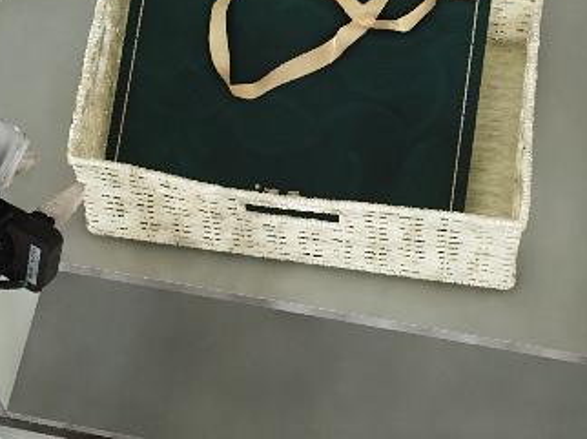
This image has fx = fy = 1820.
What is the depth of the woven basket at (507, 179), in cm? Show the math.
Physical size ≈ 39.8 cm
Edge pixels: (82, 64), (532, 120)
Size in the image = √((532 − 82)² + (120 − 64)²) = 453 px
Distance from the camera = focal length × physical size ÷ size in the image = 1820 × 39.8 ÷ 453 = 159.9 cm
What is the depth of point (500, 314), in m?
1.517
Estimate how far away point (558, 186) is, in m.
1.564
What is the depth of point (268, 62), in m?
1.582
